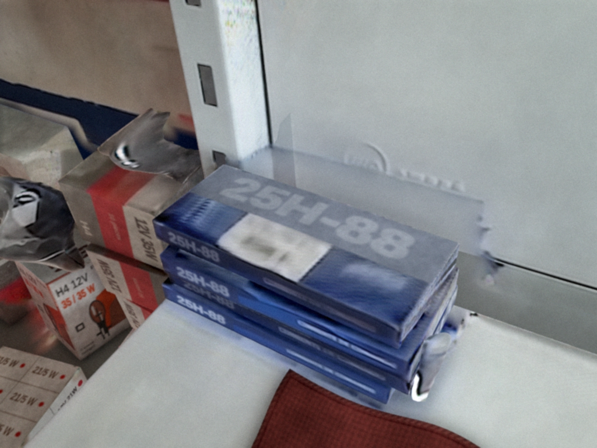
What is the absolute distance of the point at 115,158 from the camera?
28.1 cm

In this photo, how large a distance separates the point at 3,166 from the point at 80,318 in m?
0.154

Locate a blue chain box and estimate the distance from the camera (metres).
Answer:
[270,230], 0.236 metres

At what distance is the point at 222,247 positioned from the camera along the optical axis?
0.752 ft

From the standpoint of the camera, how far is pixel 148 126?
0.973ft

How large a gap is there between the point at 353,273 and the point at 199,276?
2.94 inches

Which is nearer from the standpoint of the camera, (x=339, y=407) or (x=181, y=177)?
(x=339, y=407)

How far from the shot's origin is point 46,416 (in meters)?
0.370

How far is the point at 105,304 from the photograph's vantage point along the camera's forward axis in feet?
1.535

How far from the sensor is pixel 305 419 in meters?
0.215

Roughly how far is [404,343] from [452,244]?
49 mm

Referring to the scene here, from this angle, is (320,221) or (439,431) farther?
(320,221)

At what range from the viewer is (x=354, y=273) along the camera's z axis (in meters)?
0.212

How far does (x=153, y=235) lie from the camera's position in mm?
322

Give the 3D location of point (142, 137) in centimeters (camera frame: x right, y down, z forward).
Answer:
(-8.6, -4.8, 29.1)

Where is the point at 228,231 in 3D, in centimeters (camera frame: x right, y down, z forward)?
(-3.1, 0.3, 23.7)

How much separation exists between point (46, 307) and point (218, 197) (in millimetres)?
281

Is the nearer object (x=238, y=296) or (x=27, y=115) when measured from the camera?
(x=238, y=296)
